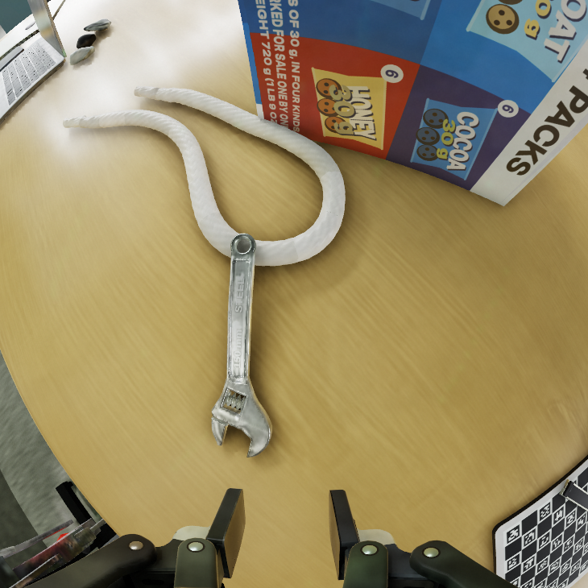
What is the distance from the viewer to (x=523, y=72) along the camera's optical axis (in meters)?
0.106

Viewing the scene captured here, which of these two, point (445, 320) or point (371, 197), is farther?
point (371, 197)

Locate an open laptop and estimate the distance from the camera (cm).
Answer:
[43, 63], 29.6 cm

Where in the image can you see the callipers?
(573, 494)

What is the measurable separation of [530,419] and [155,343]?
309 millimetres

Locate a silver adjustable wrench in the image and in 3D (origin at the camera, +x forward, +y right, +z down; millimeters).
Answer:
(237, 341), at (190, -36, 31)

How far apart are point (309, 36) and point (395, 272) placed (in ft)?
0.570

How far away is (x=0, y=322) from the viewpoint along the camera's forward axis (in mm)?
207

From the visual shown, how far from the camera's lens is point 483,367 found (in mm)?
197

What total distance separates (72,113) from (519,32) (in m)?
0.450

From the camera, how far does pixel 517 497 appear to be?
0.555 ft

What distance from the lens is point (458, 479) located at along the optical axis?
178 millimetres

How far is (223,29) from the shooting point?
0.292 metres

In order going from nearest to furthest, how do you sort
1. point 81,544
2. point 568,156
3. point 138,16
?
point 81,544, point 568,156, point 138,16

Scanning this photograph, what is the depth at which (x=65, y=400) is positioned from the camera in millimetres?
192

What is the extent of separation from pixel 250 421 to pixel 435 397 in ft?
0.427

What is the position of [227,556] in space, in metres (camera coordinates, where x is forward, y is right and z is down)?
(0.074, -0.023, 0.089)

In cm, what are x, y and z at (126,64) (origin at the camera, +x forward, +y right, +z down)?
(28.2, -22.6, -30.9)

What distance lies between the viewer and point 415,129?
0.190 metres

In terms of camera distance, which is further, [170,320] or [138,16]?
[138,16]
